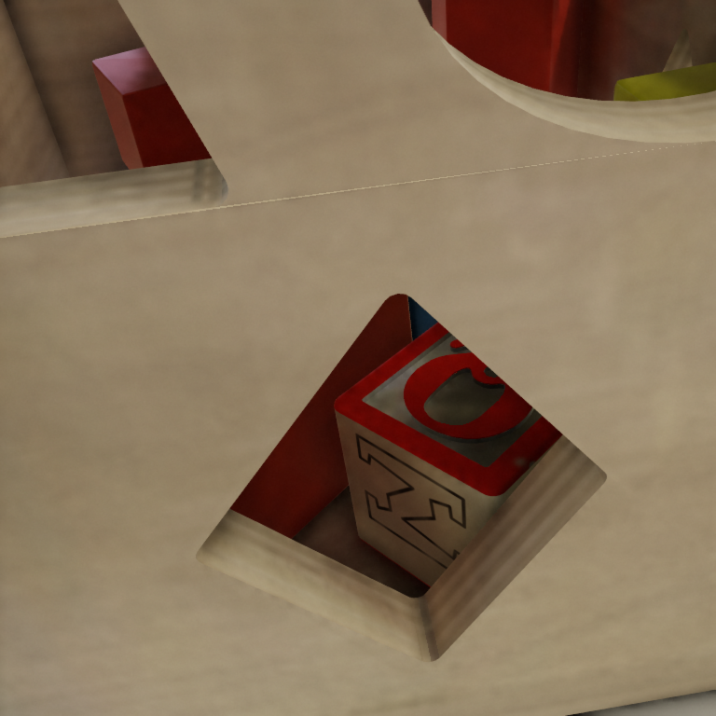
Q: How far is the surface at (x=316, y=461) from where the picture was taken? Round it. Say it as you would aloud.
A: five inches
Q: How far is the surface at (x=5, y=438) from where the picture was taken? Round it. Say it as you would aloud.
A: three inches
Q: How far is the surface at (x=433, y=392) from where the picture was taken? Round it. Say it as you would aloud.
A: four inches
Q: How far is the surface at (x=40, y=175) from where the picture was taken? Round it. Say it as you would aloud.
A: seven inches
Q: How far is the surface at (x=480, y=541) from where the picture was taken? Round it. Say it as you would aloud.
A: four inches
Q: I'm wondering how far the surface at (x=40, y=175) is from the surface at (x=5, y=438). Round it. Say it as you would aloud.
A: five inches
Q: Is the surface at (x=443, y=306) less than 1 inch away from where the picture was taken?
A: nope
